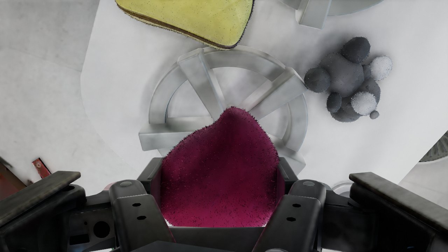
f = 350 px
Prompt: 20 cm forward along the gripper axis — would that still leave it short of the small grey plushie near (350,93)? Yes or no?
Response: No.

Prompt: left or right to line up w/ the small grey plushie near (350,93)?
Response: Right.

